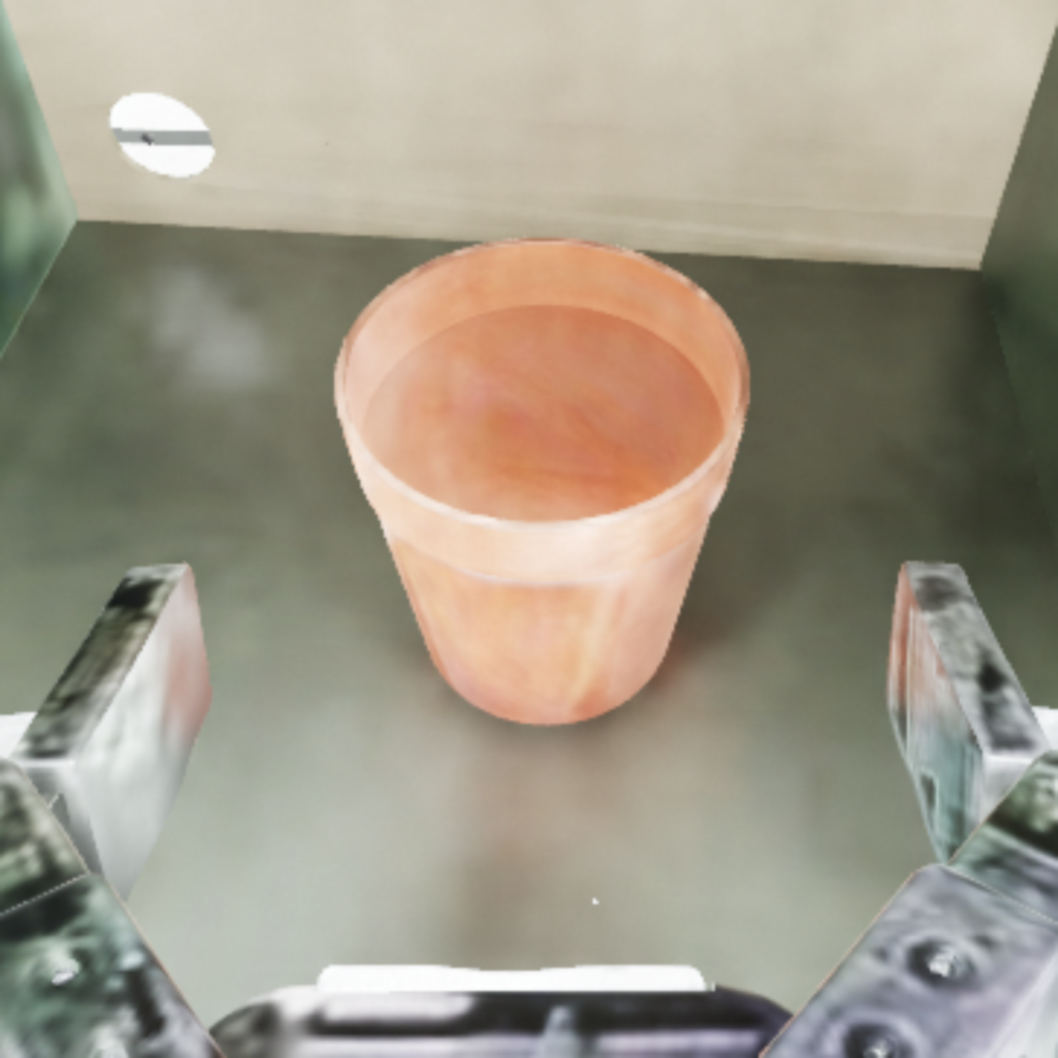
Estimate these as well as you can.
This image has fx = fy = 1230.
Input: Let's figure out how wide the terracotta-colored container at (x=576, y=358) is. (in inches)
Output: 2.8
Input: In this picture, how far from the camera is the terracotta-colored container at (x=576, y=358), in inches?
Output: 10.5
